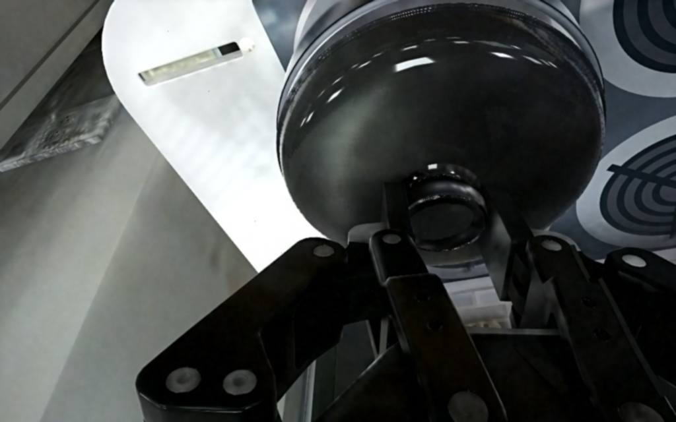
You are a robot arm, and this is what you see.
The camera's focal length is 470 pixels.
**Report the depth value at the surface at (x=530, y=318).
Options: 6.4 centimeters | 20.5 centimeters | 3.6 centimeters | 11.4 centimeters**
11.4 centimeters

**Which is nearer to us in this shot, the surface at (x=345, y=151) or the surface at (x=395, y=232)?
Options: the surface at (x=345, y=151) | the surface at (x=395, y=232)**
the surface at (x=395, y=232)

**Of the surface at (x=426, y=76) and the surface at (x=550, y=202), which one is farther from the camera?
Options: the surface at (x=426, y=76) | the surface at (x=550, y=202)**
the surface at (x=550, y=202)

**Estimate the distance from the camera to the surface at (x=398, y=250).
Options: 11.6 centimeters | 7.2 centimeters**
11.6 centimeters

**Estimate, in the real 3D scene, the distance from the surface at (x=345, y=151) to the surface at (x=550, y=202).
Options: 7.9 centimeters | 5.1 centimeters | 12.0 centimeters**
7.9 centimeters

